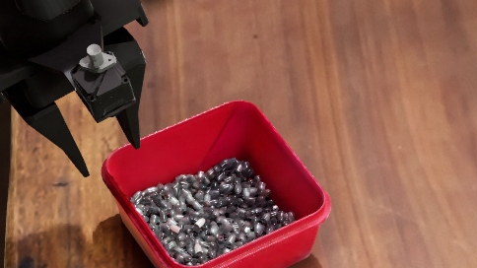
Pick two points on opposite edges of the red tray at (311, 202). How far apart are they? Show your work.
Physical span ~ 11.8 cm
Opposite edges: (135, 238), (300, 161)
Span in pixels = sqrt((300 - 135)**2 + (238 - 161)**2) = 182 px
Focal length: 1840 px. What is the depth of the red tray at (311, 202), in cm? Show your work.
Depth = focal length * physical span / span in pixels = 1840 * 11.8 / 182 = 119.3 cm
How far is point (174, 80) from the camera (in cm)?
130.9
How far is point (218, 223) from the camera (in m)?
1.216
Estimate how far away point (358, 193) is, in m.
1.251
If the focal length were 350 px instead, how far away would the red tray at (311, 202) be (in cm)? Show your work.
Depth = focal length * physical span / span in pixels = 350 * 11.8 / 182 = 22.7 cm
